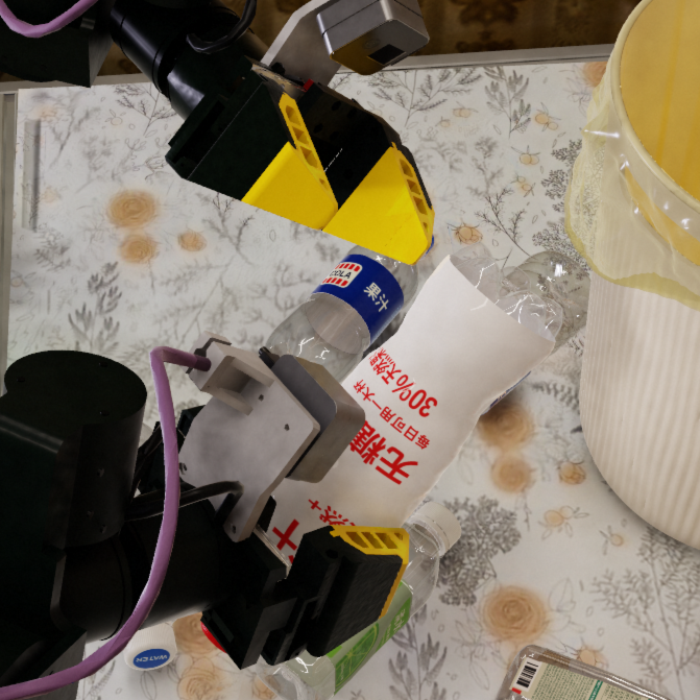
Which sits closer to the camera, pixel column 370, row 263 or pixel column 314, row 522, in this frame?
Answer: pixel column 314, row 522
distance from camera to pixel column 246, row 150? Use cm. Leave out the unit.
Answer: 84.6
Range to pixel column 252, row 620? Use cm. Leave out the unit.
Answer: 79.5
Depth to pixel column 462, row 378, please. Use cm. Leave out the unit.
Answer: 81.3
